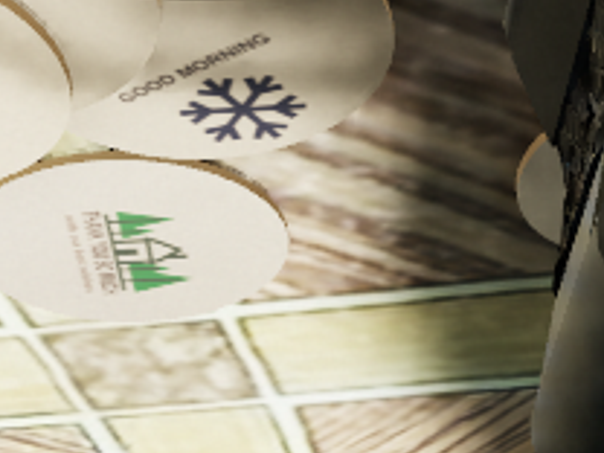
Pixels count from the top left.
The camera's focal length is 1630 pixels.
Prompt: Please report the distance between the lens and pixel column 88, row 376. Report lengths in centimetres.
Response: 31.5 cm.

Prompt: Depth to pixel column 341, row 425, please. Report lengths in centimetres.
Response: 33.9 cm.

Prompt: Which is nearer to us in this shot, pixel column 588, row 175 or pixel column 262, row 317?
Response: Pixel column 588, row 175.

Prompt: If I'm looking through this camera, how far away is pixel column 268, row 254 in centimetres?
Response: 27.1 cm.

